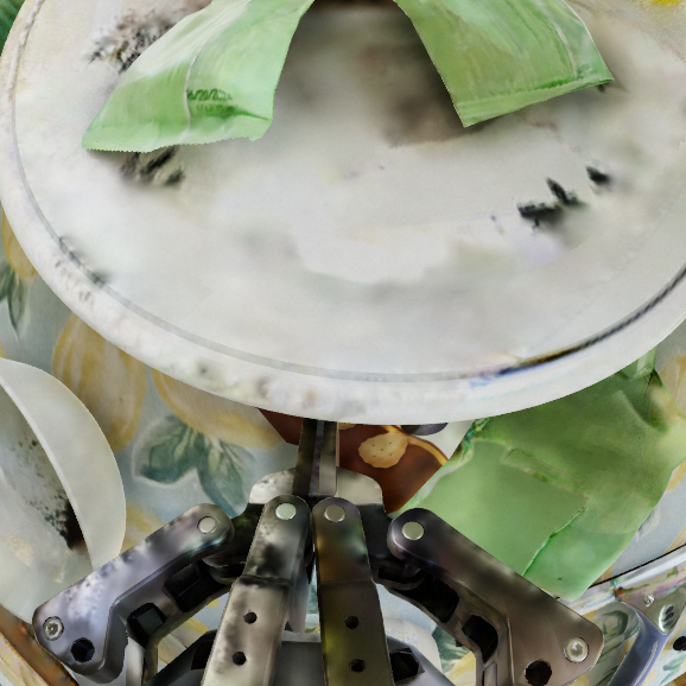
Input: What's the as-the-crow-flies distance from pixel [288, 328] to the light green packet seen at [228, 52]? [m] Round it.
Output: 0.10 metres
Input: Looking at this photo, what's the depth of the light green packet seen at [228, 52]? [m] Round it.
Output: 0.10 metres
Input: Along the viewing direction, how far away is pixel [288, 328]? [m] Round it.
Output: 0.11 metres
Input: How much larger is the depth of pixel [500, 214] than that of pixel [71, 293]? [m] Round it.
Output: 0.05 metres
